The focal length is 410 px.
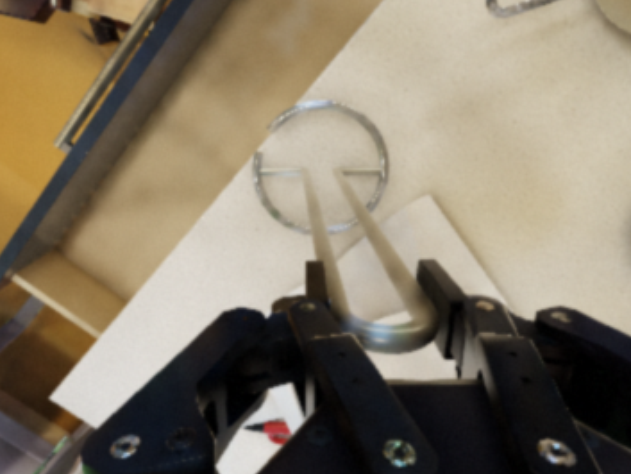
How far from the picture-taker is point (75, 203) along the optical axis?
58.7cm

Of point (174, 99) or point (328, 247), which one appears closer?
point (328, 247)

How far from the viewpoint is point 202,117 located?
59.7 centimetres

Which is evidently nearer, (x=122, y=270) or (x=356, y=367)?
(x=356, y=367)

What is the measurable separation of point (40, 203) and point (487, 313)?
56.1cm

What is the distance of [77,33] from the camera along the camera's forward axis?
3.953 ft

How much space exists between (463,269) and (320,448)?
460 mm

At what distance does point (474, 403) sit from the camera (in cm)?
8.9

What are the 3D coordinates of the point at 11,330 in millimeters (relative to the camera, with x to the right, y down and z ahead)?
(-1138, 347, 1449)

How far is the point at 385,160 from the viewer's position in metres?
0.412

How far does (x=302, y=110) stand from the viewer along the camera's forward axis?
0.392 metres

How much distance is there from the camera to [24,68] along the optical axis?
1.233m

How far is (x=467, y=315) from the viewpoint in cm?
11.9

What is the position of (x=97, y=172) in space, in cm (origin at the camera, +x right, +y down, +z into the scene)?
(-32.1, -9.5, 57.2)

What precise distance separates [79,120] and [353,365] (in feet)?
1.780

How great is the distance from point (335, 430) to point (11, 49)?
1.622 metres

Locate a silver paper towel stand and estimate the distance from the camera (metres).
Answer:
(422, 330), 0.130 metres

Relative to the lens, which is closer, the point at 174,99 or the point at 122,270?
the point at 174,99
